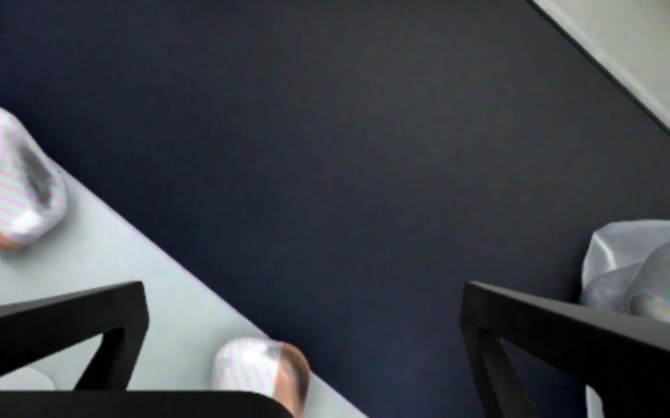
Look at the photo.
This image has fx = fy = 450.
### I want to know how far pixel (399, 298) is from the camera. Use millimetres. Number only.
220

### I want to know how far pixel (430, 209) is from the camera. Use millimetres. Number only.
218

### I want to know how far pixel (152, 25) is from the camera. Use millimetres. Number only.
210

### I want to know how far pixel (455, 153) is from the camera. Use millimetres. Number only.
217

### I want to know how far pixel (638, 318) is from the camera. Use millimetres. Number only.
72

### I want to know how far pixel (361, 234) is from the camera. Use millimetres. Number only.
218

